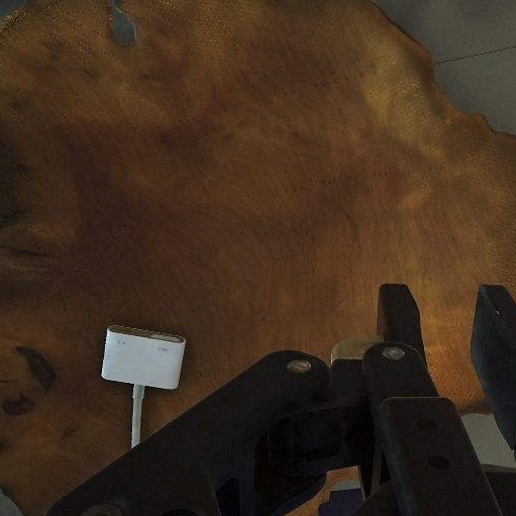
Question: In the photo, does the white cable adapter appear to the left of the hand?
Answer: Yes

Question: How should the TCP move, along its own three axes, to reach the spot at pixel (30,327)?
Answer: 0.172 meters left / 0.063 meters down / 0.122 meters forward

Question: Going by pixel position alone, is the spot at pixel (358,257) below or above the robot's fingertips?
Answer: Above

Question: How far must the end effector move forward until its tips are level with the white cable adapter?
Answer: 0.124 meters

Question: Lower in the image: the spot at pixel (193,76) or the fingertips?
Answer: The fingertips

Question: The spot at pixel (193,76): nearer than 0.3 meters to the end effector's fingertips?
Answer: Yes

